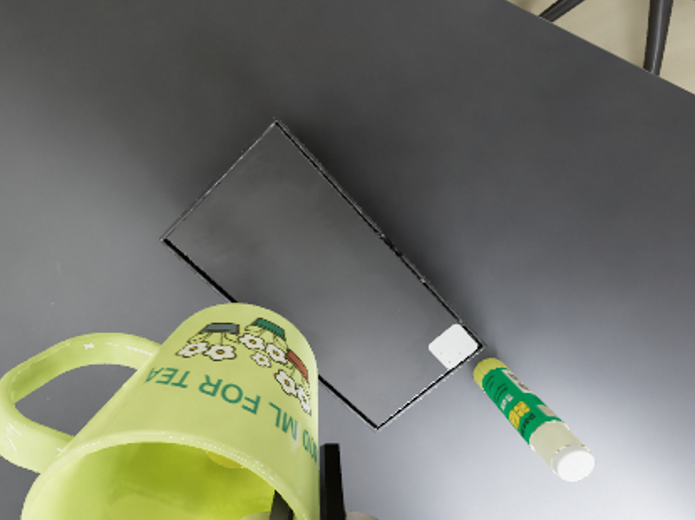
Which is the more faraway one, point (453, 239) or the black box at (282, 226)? point (453, 239)
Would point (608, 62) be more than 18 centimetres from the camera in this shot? Yes
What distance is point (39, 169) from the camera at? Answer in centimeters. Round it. 25
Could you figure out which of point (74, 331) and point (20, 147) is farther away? point (74, 331)
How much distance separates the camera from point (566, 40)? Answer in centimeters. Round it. 28
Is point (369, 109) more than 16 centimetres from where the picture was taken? Yes
